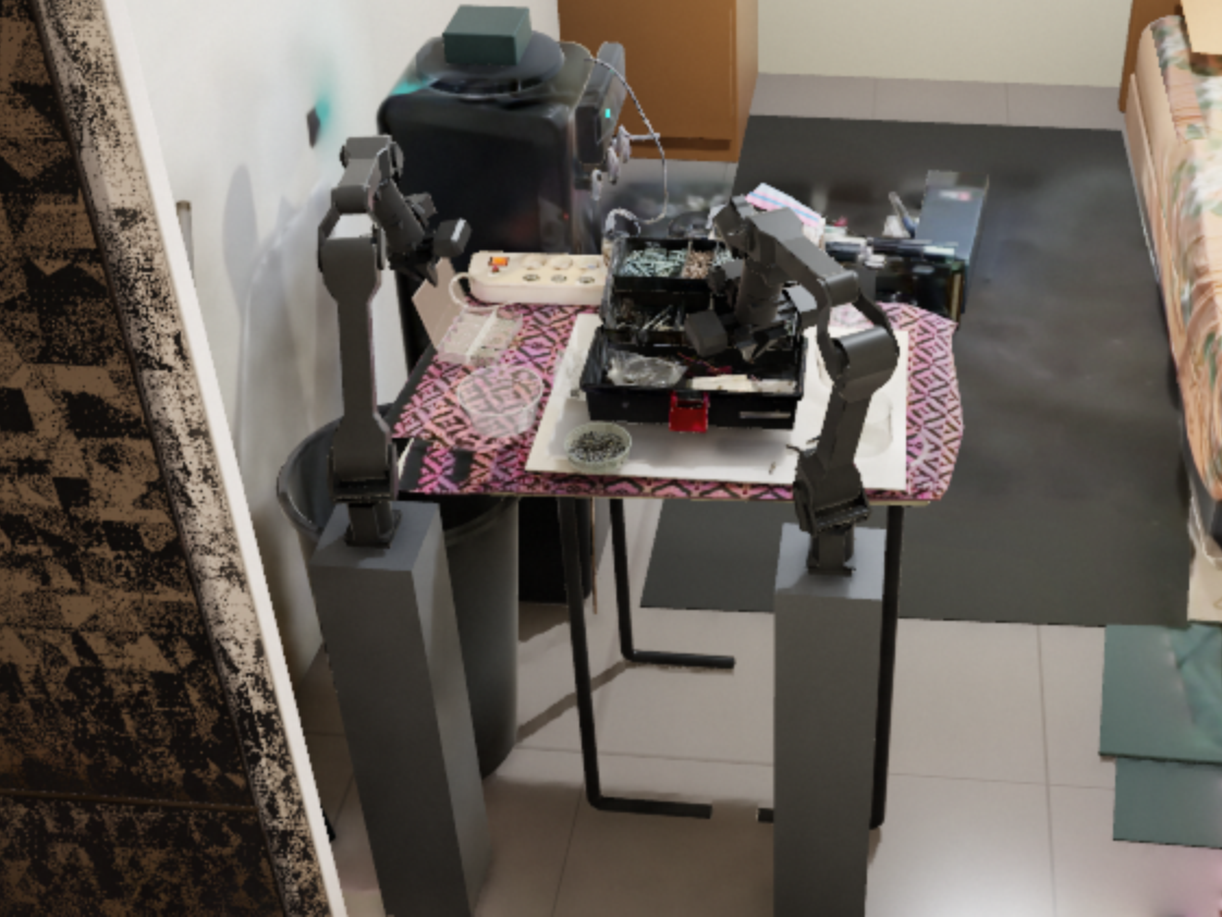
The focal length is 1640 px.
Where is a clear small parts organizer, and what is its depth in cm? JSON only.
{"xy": [438, 306], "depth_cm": 253.4}
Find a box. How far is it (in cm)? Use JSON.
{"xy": [510, 29], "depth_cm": 266.9}
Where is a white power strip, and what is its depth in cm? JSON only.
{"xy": [495, 271], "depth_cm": 264.7}
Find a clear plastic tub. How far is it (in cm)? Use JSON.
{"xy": [499, 412], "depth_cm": 241.3}
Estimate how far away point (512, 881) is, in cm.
267.6
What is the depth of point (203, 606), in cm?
167.9
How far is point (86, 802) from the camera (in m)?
1.88
